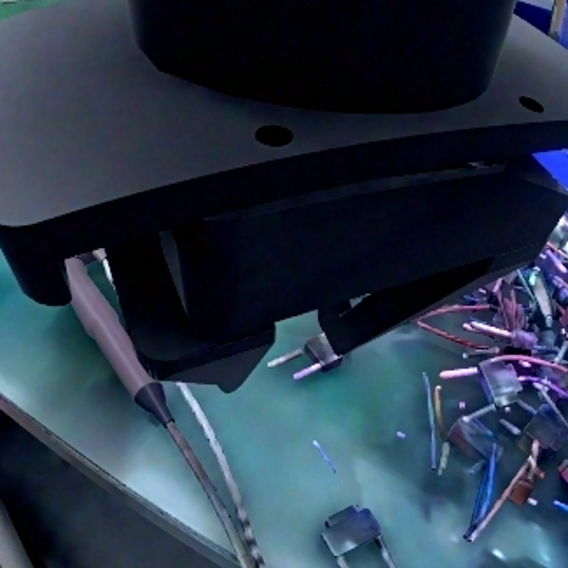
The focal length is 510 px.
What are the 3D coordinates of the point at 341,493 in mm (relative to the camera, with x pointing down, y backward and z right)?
(89, -204, 27)

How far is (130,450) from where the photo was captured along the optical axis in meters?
0.214

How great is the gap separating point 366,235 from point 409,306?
0.048 meters

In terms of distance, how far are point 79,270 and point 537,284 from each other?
0.844 feet

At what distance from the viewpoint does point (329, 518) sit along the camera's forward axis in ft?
0.618

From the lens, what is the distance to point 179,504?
19.6 cm

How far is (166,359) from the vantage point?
0.067 metres

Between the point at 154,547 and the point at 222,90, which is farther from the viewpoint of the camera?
the point at 154,547

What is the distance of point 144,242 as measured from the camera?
0.256ft

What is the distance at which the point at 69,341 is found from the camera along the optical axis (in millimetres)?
260

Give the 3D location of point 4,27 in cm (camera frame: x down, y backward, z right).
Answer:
(-4.9, -7.4, -4.8)

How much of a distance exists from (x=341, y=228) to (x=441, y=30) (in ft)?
0.088

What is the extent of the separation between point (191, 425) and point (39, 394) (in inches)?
3.28

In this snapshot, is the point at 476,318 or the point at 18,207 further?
the point at 476,318

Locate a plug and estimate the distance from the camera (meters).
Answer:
(360,532), 0.183 meters

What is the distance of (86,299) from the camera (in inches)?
10.10

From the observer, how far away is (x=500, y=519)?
0.195 meters
